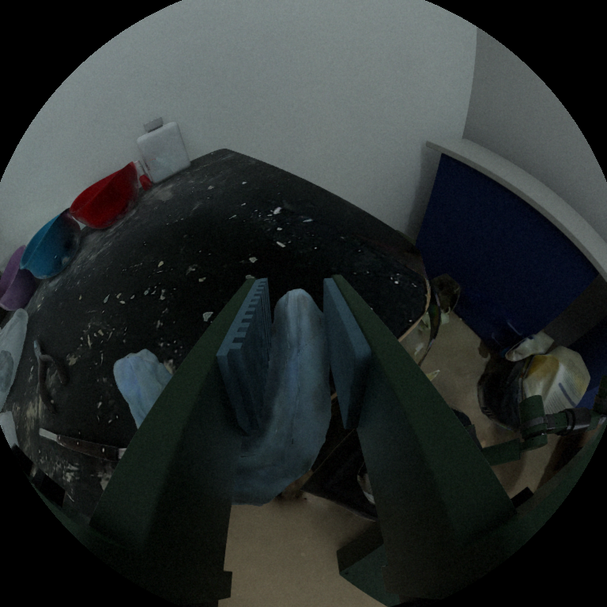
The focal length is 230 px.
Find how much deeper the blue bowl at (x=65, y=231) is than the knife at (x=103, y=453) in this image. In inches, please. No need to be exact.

4

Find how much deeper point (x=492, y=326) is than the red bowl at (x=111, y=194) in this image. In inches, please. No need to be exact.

29

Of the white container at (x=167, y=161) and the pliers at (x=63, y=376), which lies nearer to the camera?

pliers

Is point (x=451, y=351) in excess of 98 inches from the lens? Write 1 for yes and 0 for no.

0

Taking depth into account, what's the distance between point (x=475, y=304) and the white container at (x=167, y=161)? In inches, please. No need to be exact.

55

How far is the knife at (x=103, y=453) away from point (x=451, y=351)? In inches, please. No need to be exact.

52

